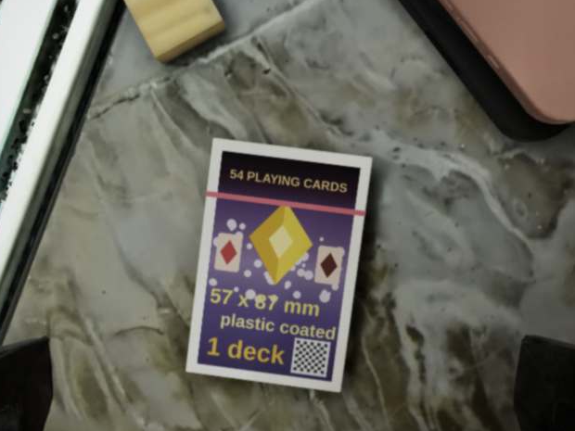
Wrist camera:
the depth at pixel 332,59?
22.7 centimetres
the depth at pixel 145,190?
23.2 centimetres
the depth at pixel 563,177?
22.9 centimetres
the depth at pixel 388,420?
23.5 centimetres
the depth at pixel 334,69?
22.8 centimetres
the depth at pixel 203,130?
23.0 centimetres
